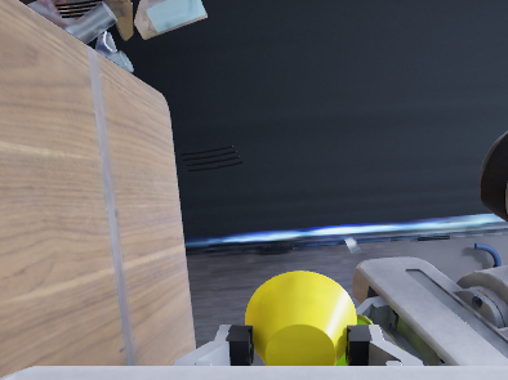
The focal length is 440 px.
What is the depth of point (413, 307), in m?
0.35
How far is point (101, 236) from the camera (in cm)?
42.2
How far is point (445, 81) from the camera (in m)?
1.68
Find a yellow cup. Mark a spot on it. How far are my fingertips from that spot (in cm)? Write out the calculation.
Where the fingertips would meet: at (299, 337), depth ≈ 20.3 cm
Yellow cup: at (298, 302), depth ≈ 18.8 cm
Ahead = object depth - fingertip depth = 18.8 - 20.3 = -1.5 cm
Right of the fingertips ≈ 0.0 cm
Down from the fingertips ≈ -1.8 cm
Distance = sqrt(ahead^2 + right^2 + down^2) = sqrt((-1.5)^2 + 0.0^2 + (-1.8)^2) = 2.3 cm
